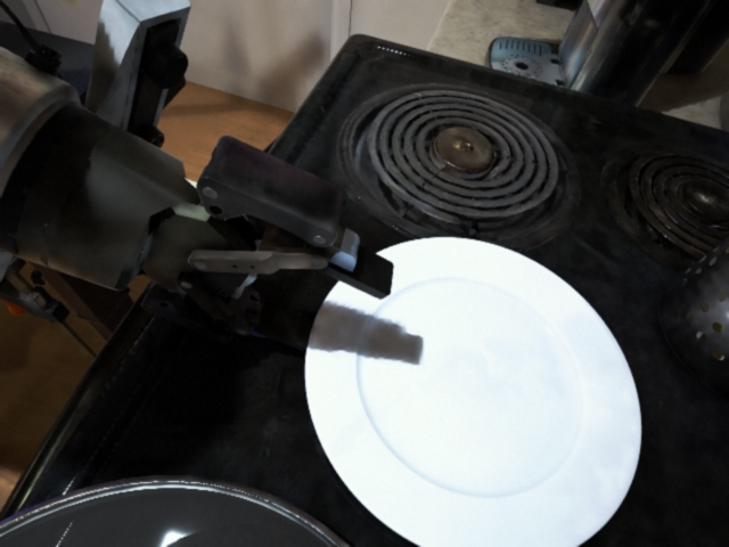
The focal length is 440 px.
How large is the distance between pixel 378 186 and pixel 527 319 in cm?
19.9

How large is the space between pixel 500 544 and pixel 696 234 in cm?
33.1

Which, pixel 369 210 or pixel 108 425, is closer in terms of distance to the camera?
pixel 108 425

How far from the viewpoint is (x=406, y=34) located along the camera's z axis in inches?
56.03

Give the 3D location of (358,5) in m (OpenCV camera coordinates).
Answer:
(-0.020, -0.855, 1.398)

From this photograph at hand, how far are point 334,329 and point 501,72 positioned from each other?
0.401 metres

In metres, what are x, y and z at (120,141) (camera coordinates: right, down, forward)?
(-0.108, -0.058, 0.194)

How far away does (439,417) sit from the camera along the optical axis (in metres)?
0.286

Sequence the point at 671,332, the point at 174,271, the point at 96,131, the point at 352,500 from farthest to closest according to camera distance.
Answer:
the point at 671,332 > the point at 352,500 > the point at 174,271 > the point at 96,131

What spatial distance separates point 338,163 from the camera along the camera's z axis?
41.7 cm

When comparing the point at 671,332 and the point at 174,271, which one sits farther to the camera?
the point at 671,332

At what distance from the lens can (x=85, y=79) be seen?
63.2cm

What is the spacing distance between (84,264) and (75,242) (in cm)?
1.2

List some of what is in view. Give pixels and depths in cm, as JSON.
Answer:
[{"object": "white plate", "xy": [517, 406], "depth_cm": 29.5}]

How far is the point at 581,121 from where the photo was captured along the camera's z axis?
1.635ft

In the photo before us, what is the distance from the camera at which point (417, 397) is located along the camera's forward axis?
0.958ft

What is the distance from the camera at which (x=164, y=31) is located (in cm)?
21.4

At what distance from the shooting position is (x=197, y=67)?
1.860 m
